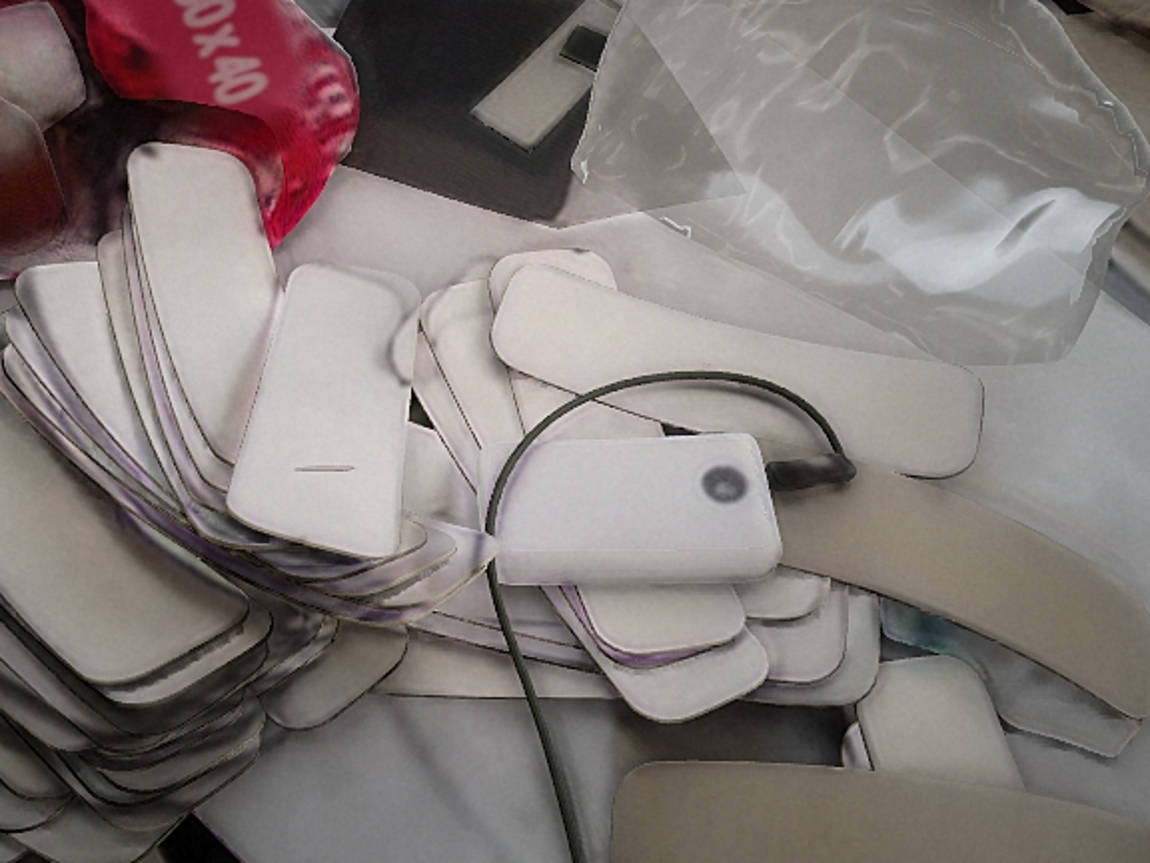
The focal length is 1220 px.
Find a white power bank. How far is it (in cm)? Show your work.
Pixel: (677, 502)
Edge pixels: (673, 437), (676, 583)
Size in pixels = sqrt((676 - 673)**2 + (583 - 437)**2) = 146 px
True size ~ 7.0 cm
Distance from the camera = focal length * true size / size in pixels = 1220 * 7.0 / 146 = 58.5 cm
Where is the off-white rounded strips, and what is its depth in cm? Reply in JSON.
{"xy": [132, 628], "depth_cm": 46.0}
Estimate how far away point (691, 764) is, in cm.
52.5
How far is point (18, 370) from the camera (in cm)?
55.5
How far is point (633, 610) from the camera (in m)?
0.55
